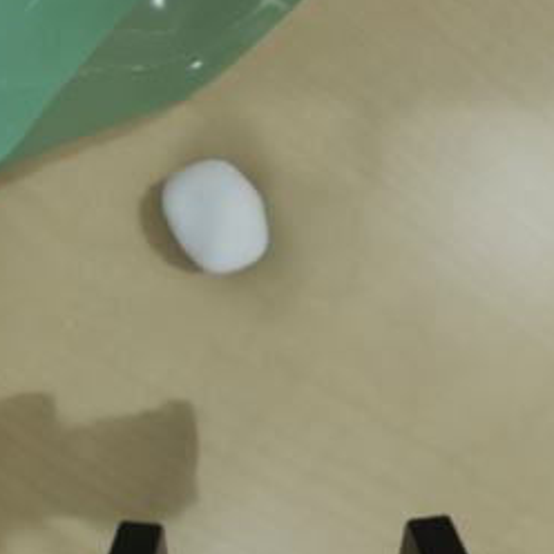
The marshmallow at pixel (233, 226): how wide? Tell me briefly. Something like 25 mm.
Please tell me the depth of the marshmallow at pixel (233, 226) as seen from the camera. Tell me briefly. Looks like 133 mm.
